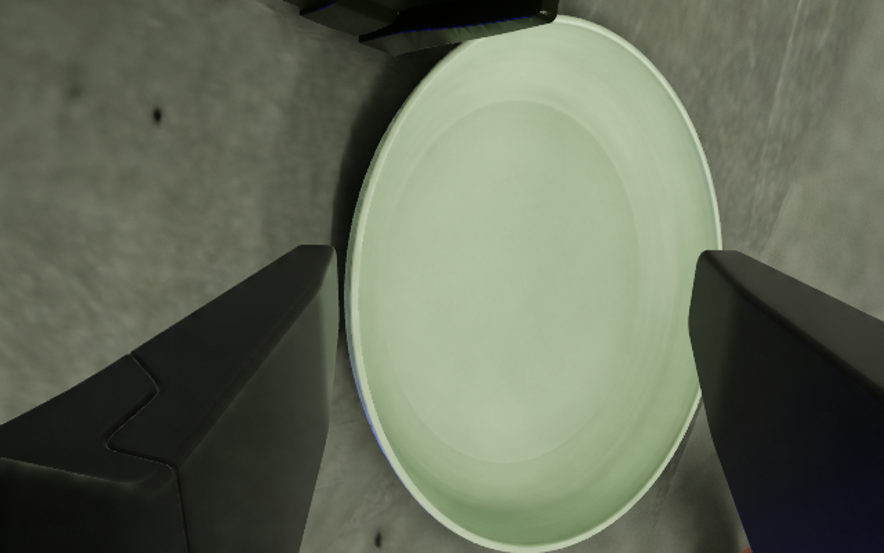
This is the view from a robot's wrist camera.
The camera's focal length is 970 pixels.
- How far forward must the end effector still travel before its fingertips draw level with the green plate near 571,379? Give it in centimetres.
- approx. 23.2 centimeters
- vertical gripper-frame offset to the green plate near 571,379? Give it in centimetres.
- down 17.0 centimeters
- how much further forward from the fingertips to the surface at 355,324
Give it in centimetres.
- approx. 15.8 centimeters
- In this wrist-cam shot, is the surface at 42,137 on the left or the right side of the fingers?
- left
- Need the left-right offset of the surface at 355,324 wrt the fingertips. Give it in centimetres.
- left 3.5 centimeters
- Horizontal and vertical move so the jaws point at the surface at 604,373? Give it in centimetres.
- right 6.0 centimeters / down 17.6 centimeters
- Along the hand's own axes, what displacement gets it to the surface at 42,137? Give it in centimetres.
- left 11.6 centimeters / down 3.7 centimeters / forward 15.2 centimeters
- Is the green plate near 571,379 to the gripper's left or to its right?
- right
